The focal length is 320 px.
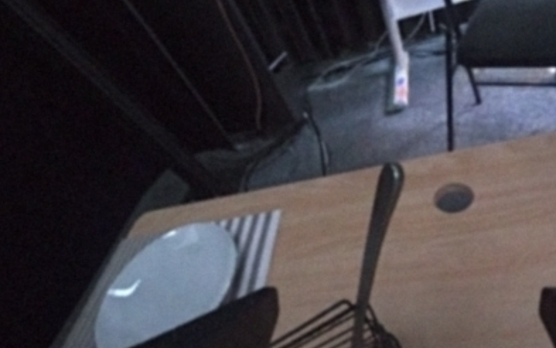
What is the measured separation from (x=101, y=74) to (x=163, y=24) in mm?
311

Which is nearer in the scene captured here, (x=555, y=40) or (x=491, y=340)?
(x=491, y=340)

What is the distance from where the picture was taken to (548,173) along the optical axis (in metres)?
0.31

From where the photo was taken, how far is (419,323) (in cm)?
28.1

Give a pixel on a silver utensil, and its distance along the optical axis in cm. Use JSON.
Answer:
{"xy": [394, 184], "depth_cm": 15.2}

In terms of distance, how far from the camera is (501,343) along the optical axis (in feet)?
0.74

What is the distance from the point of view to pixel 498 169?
0.35 m

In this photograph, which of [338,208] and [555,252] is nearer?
[555,252]

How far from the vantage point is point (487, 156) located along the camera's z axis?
1.235 ft

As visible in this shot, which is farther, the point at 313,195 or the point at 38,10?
the point at 38,10

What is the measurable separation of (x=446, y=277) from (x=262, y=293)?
282 millimetres

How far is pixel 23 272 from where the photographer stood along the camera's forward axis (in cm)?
125.1

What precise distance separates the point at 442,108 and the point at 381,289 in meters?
1.31

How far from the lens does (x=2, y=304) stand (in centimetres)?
119.2

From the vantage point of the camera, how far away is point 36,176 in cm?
135.6

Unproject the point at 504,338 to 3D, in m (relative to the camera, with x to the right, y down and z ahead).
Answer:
(0.208, 0.152, 0.227)

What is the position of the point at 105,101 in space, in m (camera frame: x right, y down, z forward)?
(-0.518, -0.217, 1.412)

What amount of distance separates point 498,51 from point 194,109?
111.5 centimetres
